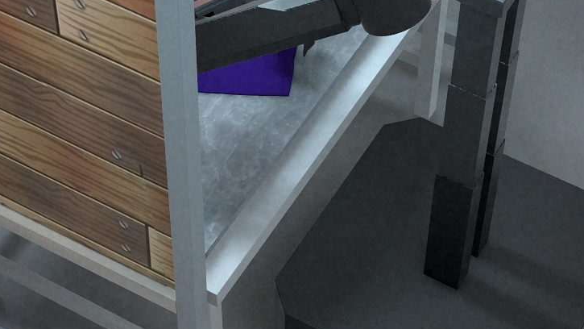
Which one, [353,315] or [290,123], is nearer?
[290,123]

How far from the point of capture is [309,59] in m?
3.117

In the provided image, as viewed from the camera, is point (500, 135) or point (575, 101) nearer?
point (500, 135)

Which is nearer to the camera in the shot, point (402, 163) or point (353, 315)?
point (353, 315)

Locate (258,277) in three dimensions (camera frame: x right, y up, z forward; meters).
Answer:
(-0.077, -0.258, 3.722)

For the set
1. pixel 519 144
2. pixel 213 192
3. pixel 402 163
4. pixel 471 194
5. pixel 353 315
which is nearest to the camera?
pixel 213 192

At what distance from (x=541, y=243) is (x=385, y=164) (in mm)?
389

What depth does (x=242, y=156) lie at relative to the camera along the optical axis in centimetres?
297.3

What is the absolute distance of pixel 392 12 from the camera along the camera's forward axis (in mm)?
2592

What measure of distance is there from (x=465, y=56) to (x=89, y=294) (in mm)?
1227

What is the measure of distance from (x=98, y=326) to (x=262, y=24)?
1210mm

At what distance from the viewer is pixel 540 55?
4135mm

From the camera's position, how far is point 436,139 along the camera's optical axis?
3645mm

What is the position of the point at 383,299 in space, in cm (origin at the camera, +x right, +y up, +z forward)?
(18.9, -28.0, 338.7)

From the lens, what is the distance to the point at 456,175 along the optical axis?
312.2 centimetres

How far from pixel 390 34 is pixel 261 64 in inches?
20.80

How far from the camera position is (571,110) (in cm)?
402.5

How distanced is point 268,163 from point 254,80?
0.195 meters

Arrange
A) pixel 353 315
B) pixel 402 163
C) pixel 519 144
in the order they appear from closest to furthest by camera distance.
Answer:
pixel 353 315 → pixel 402 163 → pixel 519 144

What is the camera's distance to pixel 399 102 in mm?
4040

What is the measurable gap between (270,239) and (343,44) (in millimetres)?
778

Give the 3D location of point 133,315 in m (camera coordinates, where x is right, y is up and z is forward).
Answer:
(-0.356, -0.339, 3.659)

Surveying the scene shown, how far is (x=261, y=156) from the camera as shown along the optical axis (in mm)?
2974
